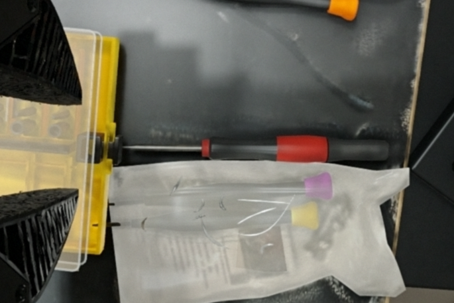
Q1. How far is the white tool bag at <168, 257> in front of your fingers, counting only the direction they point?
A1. ~3.5 inches

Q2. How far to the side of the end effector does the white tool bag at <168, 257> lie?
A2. 0.5 inches right

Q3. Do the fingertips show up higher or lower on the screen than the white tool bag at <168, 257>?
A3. higher

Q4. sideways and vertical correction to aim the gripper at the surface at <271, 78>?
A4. 2.7 inches right / 1.4 inches up

